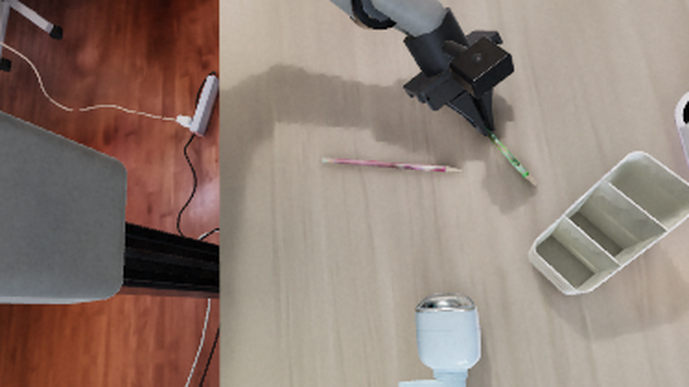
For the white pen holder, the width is 7 cm.
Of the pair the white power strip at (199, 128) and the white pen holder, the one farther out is the white power strip.
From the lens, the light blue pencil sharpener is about 39 cm away.
